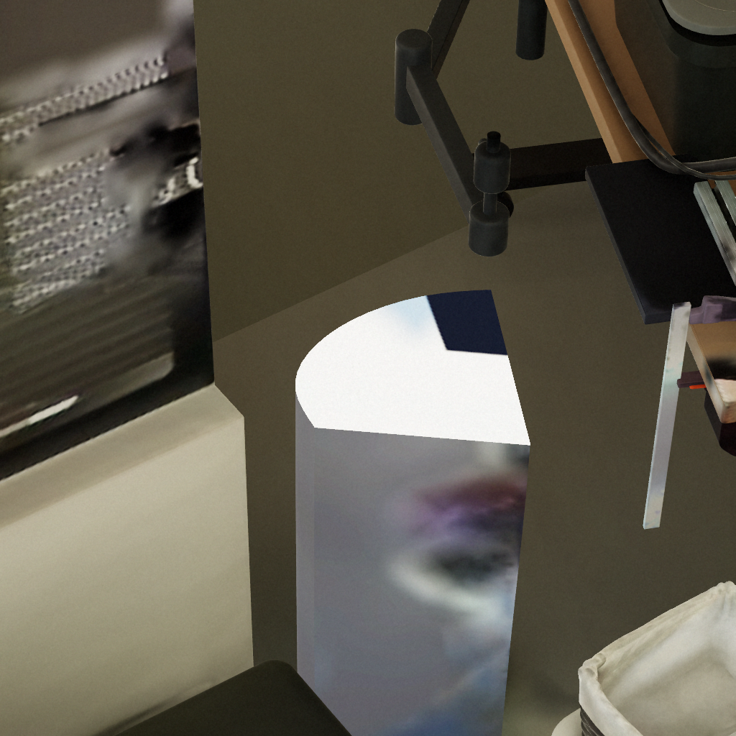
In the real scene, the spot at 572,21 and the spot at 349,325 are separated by 0.53 m, point to point.
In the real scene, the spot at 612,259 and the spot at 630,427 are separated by 0.36 m, point to point.
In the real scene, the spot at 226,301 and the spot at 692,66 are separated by 1.20 m, point to point.
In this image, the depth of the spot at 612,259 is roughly 3.56 m.
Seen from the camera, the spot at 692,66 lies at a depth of 2.44 m.
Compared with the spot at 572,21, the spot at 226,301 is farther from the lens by 0.72 m.
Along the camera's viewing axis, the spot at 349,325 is 2.49 m out.
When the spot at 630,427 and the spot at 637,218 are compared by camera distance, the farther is the spot at 630,427.
